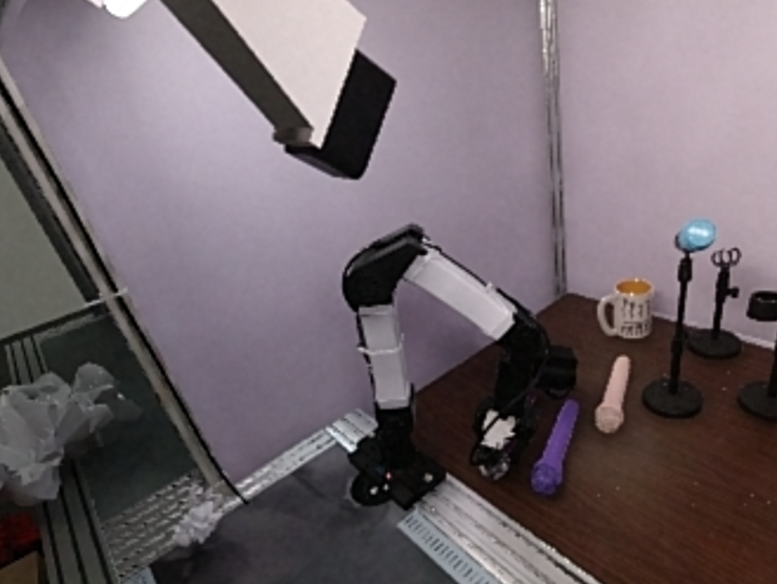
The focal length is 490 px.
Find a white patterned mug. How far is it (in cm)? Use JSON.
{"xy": [636, 306], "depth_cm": 113.6}
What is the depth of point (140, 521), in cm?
90.8
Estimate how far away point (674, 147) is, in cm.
108.4
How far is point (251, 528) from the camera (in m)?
0.860
